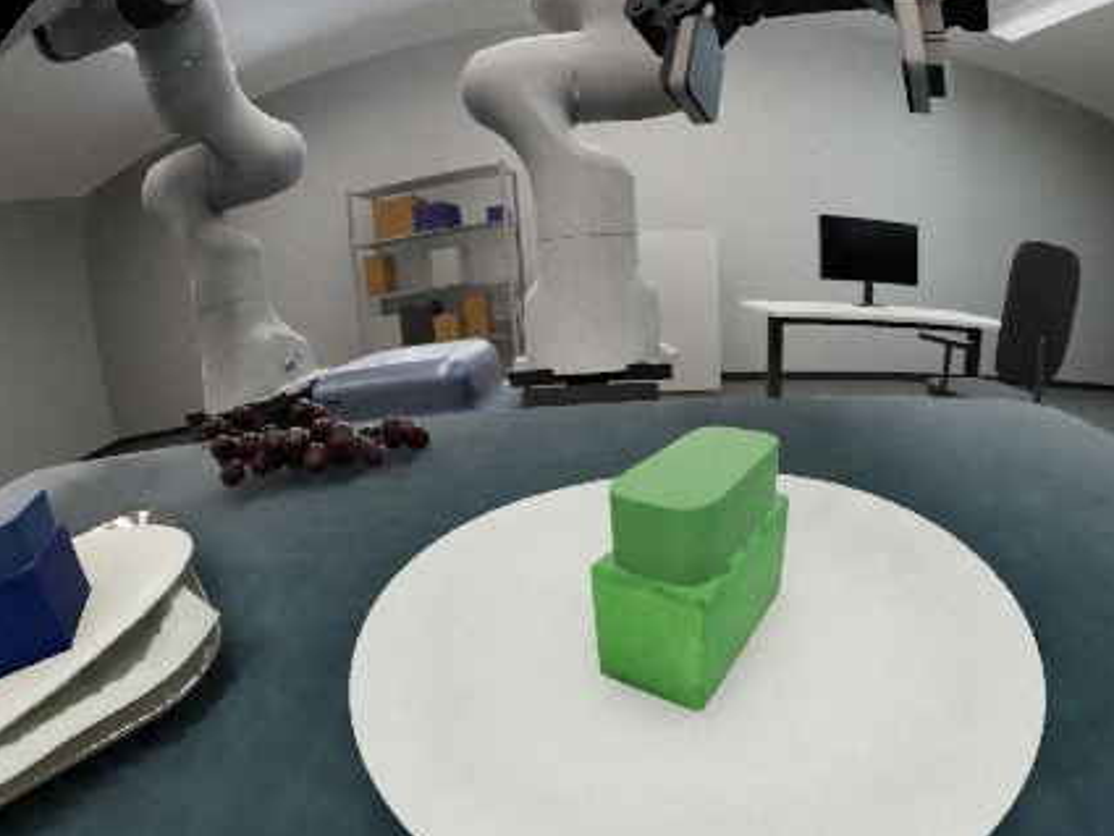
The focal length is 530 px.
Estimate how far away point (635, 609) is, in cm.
12.5
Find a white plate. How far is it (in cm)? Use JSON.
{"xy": [638, 813], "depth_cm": 9.8}
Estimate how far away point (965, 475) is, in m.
0.263
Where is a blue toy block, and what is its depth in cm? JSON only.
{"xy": [40, 609], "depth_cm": 11.4}
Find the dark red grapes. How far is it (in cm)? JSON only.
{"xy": [263, 454], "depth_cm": 29.3}
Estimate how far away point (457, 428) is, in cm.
40.1
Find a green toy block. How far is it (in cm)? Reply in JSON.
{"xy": [672, 525], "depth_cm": 11.3}
